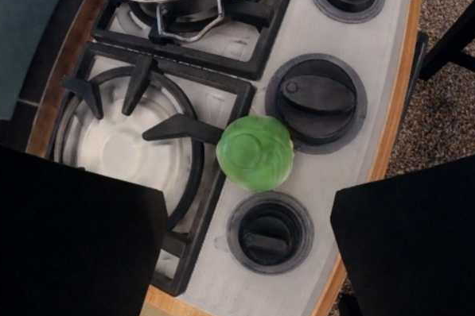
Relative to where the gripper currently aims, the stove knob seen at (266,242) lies 1 cm to the right and 5 cm down.
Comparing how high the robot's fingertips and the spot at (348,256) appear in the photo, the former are higher.
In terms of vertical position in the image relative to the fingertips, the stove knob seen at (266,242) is further down.
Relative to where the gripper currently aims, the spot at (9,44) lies 16 cm to the left and 4 cm up.
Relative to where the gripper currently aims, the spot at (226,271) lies 1 cm to the left and 9 cm down.
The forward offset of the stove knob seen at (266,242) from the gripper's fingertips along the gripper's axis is 3 cm.
